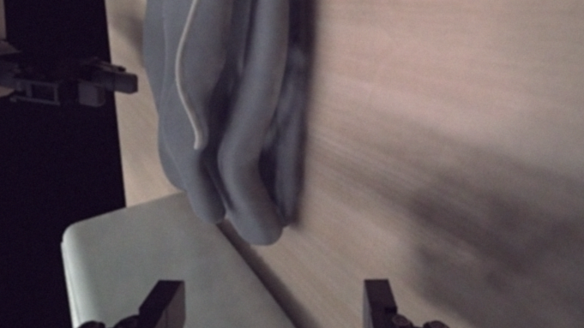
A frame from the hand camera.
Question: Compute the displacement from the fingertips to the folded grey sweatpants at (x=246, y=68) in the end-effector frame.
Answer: Left: 16 millimeters; up: 75 millimeters; forward: 53 millimeters

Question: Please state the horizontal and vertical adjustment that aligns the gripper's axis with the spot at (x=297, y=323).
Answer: Right: 3 millimeters; down: 64 millimeters

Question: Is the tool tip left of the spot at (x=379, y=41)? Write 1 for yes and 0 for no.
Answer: 1

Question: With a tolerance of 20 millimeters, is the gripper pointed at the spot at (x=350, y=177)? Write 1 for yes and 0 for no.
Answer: 0

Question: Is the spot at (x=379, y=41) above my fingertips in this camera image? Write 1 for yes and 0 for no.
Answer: 1

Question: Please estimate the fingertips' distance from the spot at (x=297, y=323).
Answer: 107 millimeters

